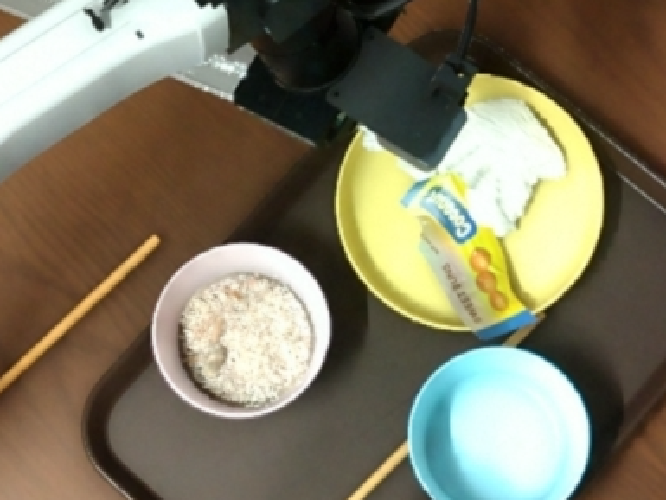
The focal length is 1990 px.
Prompt: depth of the pale pink bowl @ (165, 312)
Reply in plain English.
Response: Estimated at 1.36 m.

Prompt: If I drew a straight line from the pale pink bowl @ (165, 312) to the blue bowl @ (528, 447), how long would it be? Reply in plain English.
Response: Approximately 0.26 m.

Prompt: From this vantage point, how far off is the yellow plate @ (538, 272)? Reply in plain English.
Response: Estimated at 1.38 m.

Prompt: Give the depth of the larger white tissue @ (490, 135) relative to the camera. Reply in plain English.
Response: About 1.39 m from the camera.

